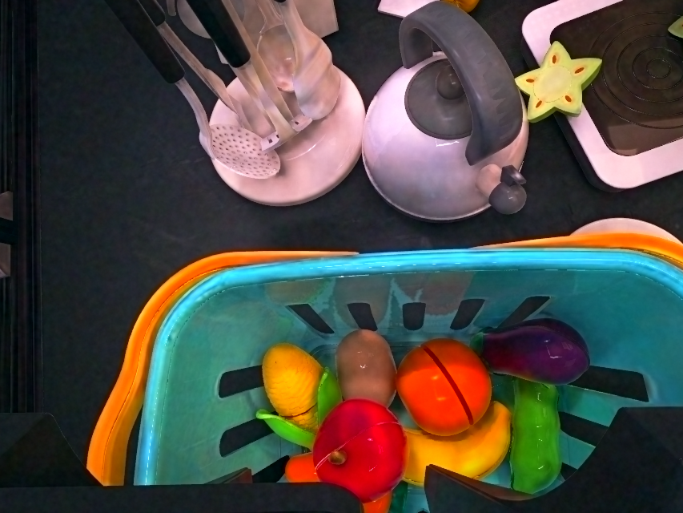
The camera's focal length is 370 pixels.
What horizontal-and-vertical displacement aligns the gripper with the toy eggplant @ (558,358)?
11.4 cm to the right and 1.4 cm up
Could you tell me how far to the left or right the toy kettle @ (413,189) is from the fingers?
5.2 cm to the right
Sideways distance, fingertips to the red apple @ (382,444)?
2.2 cm to the right
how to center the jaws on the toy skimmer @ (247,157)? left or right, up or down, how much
6.9 cm to the left and 10.5 cm up
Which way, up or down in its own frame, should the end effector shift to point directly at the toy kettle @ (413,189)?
up
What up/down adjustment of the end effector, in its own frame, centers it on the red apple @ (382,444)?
2.7 cm down
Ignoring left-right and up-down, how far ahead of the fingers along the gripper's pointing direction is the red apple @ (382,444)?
4.0 cm
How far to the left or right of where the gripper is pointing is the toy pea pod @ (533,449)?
11.5 cm to the right
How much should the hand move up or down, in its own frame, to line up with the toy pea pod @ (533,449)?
5.4 cm down
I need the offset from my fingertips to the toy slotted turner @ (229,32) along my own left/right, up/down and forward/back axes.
4.9 cm to the left, 16.9 cm up and 9.1 cm forward
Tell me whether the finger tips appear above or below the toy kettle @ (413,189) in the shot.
below
